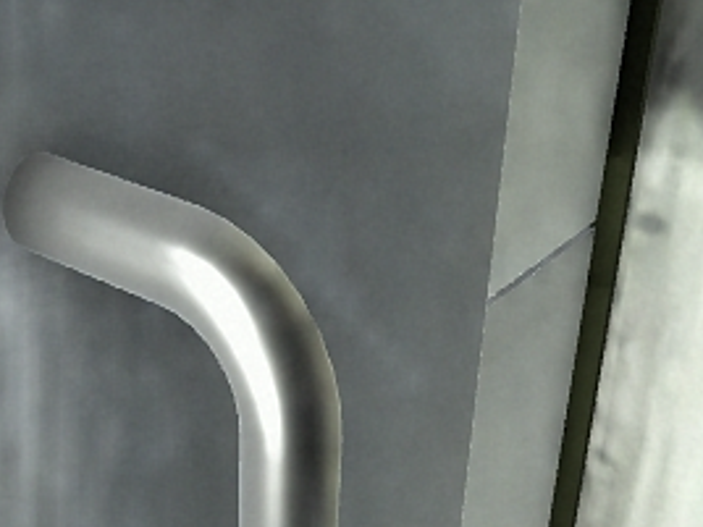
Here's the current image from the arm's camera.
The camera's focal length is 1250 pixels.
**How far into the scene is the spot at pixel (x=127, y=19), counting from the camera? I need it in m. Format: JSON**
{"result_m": 0.10}

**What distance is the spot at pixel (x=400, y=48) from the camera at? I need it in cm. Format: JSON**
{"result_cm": 14}

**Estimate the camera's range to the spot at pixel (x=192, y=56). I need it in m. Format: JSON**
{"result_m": 0.11}

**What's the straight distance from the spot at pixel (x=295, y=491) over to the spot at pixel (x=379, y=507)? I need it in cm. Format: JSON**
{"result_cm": 8}

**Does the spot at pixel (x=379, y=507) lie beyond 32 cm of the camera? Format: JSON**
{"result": false}

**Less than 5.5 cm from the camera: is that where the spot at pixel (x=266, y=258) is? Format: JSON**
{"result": false}

